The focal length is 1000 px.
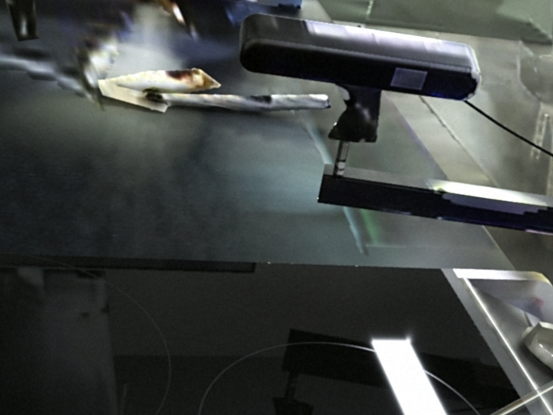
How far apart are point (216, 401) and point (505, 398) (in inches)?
8.28

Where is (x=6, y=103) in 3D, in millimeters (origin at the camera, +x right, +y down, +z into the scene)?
(-273, -106, 1021)

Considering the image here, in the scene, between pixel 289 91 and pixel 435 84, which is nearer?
pixel 435 84

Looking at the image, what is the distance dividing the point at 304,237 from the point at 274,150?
0.572 feet

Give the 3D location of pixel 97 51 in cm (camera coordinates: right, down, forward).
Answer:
(-21.3, -18.6, 119.3)

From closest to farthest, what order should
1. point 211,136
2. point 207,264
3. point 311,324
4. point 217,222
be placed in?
point 311,324, point 207,264, point 217,222, point 211,136

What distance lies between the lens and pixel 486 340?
77.1 cm

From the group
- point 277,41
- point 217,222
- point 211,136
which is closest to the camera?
point 277,41

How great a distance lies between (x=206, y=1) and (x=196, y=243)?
68.9 centimetres

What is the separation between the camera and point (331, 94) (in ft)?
3.936

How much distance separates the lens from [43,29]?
1226mm

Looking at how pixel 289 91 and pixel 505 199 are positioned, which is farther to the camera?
pixel 289 91

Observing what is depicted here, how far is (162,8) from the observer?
137.8cm

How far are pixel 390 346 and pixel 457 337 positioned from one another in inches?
2.37

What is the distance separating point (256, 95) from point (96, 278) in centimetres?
40.6

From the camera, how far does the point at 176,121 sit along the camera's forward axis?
41.42 inches

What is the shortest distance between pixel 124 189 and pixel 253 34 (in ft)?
0.883

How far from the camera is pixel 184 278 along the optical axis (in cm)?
77.9

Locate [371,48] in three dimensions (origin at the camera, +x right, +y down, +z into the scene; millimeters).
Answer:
(67, -112, 698)

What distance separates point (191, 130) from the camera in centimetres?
103.8

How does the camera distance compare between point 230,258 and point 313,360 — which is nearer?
point 313,360

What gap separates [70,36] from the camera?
122.1cm

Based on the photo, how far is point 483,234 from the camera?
943 mm
